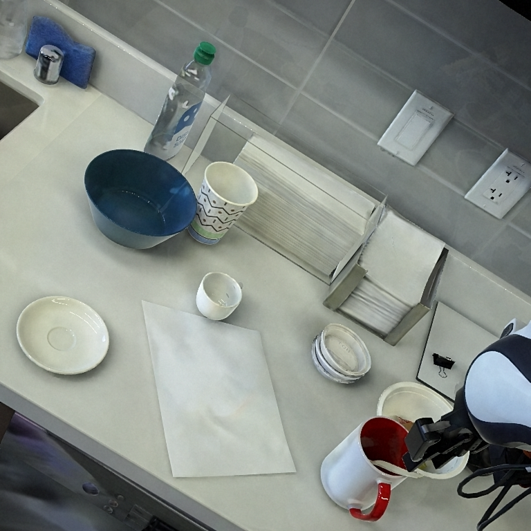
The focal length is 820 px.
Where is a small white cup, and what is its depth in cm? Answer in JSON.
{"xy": [213, 293], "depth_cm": 124.0}
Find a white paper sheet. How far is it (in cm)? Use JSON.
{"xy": [227, 438], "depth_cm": 110.0}
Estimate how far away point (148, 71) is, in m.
1.375
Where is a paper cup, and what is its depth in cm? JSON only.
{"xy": [224, 203], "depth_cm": 122.7}
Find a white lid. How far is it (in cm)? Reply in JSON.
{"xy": [348, 361], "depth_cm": 125.7}
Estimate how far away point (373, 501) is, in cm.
109.8
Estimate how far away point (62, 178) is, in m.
1.269
